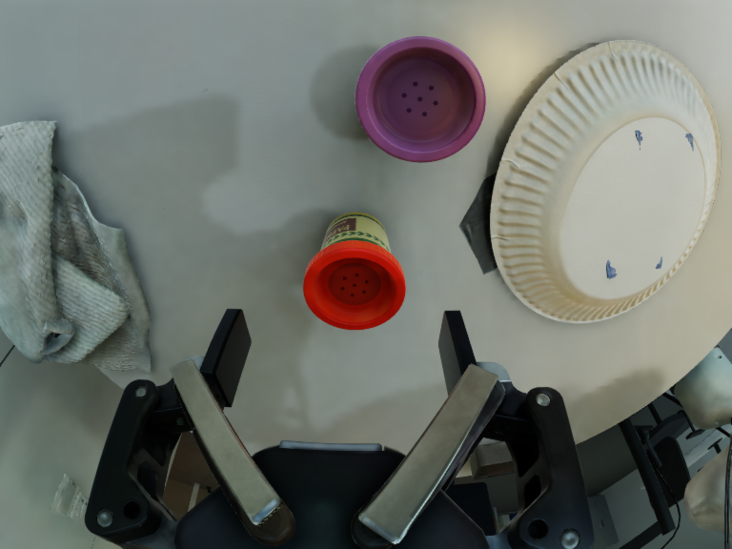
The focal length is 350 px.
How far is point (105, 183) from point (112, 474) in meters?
0.198

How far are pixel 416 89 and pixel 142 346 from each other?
304 millimetres

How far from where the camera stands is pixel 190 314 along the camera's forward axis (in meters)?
0.252

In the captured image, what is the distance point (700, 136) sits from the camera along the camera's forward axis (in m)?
0.144

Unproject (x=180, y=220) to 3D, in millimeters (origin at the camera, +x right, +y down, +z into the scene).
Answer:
(-123, -36, 205)

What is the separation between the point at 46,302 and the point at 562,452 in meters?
0.295

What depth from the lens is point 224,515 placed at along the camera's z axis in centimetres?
7.0

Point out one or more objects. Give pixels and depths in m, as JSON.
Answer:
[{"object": "white paper plate", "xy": [587, 208], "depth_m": 0.178}]

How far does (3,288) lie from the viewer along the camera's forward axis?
140 millimetres

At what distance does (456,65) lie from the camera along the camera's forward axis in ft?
0.368

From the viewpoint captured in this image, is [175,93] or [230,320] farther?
[175,93]

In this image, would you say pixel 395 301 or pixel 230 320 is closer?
pixel 230 320

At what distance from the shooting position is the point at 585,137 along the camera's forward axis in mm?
156

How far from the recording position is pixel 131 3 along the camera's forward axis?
12.2cm

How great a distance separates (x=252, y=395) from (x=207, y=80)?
27.5 centimetres

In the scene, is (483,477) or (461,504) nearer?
(483,477)

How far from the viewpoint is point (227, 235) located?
0.213 metres

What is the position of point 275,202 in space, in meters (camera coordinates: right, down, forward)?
(-0.054, -0.043, 0.201)
